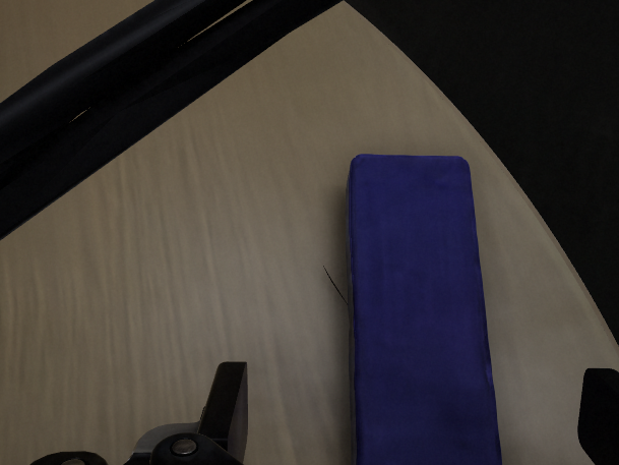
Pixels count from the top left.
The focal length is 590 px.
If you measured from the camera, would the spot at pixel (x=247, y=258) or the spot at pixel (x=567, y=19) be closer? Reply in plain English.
Measured from the camera, the closer of the spot at pixel (x=247, y=258) and the spot at pixel (x=567, y=19) is the spot at pixel (x=247, y=258).
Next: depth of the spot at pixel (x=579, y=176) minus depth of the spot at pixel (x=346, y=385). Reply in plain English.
The range offset of the spot at pixel (x=579, y=176) beyond the spot at pixel (x=346, y=385) is 33.2 inches.
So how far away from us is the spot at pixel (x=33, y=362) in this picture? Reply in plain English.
Looking through the camera, the spot at pixel (x=33, y=362) is about 9.4 inches away.
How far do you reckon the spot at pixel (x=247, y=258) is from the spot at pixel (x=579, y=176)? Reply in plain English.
The straight-line distance between the spot at pixel (x=247, y=258) and the spot at pixel (x=579, y=176) is 38.7 inches.
